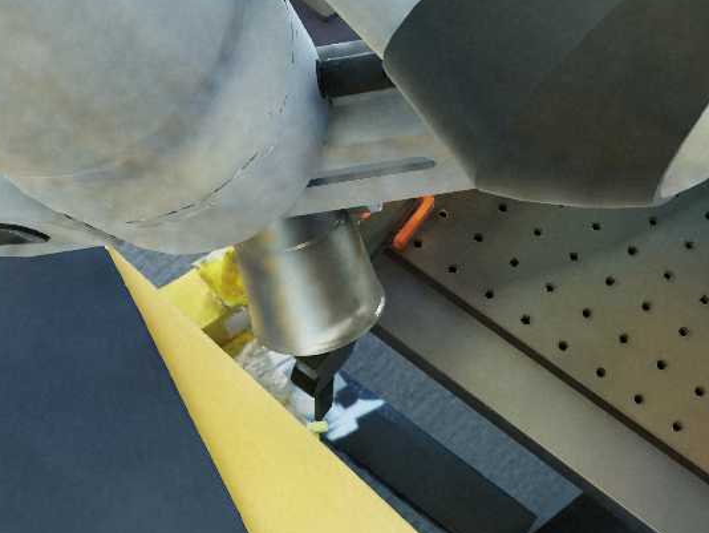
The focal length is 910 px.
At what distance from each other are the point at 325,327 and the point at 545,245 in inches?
7.04

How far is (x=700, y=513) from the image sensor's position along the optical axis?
18.64 inches

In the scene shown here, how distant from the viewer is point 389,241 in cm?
51.8

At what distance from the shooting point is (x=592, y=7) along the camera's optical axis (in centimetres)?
13.4

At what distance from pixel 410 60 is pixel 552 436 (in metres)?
0.364

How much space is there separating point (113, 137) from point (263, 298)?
0.215m

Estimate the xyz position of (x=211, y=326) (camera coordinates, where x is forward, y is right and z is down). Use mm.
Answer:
(938, -142, 61)

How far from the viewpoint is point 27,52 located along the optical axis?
157 millimetres

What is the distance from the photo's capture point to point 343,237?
0.396 m

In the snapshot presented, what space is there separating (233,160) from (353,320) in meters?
0.185

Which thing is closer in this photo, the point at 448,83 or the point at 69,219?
the point at 448,83

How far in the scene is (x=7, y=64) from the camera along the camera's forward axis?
0.158m

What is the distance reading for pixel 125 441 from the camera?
474 millimetres

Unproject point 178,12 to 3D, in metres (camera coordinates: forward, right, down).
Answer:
(0.178, -0.032, -0.047)

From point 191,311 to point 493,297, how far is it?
0.494m

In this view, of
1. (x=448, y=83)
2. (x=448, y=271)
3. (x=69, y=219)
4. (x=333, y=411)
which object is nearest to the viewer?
(x=448, y=83)

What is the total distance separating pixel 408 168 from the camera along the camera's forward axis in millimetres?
317

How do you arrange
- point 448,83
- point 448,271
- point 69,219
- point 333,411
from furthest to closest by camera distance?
point 333,411
point 448,271
point 69,219
point 448,83

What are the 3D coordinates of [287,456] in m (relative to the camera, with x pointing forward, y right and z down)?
(0.484, -0.035, 0.100)

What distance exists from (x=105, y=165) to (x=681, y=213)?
417 mm

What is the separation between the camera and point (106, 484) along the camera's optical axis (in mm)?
462
